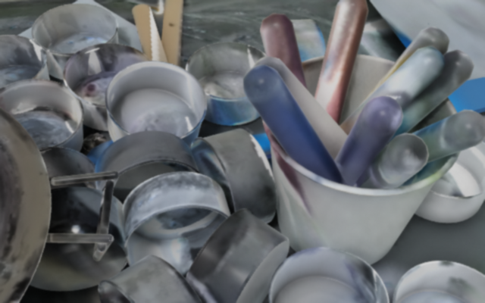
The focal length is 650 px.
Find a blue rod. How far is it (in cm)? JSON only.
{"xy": [298, 135], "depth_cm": 20.4}
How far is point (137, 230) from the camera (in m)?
0.252
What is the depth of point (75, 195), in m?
0.224
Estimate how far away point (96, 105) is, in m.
0.284
